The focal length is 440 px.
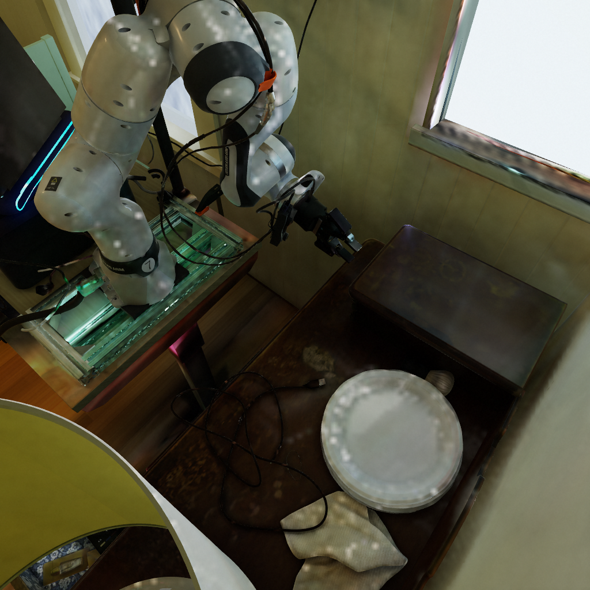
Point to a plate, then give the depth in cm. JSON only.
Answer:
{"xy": [378, 424], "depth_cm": 84.9}

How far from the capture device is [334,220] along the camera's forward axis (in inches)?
38.84

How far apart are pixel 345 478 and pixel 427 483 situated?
0.466 ft

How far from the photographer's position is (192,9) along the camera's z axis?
1.823 feet

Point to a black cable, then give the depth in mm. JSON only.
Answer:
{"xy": [316, 384], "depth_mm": 914}

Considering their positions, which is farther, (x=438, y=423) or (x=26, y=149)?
(x=26, y=149)

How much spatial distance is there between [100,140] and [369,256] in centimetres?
67.7

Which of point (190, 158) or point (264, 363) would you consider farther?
point (190, 158)

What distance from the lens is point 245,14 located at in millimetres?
581

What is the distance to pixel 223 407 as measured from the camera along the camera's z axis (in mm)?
899

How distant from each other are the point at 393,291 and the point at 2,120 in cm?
91.7

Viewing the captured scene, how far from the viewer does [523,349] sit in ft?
2.714

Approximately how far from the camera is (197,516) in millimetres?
784

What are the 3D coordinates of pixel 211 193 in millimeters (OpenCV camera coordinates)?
(-225, -271, 1190)

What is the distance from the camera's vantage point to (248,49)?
1.859 ft

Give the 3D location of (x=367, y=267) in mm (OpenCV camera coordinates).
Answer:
(156, -59, 951)

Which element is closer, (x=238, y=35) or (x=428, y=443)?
(x=238, y=35)

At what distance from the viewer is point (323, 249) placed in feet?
3.586

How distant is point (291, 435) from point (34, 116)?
0.938 m
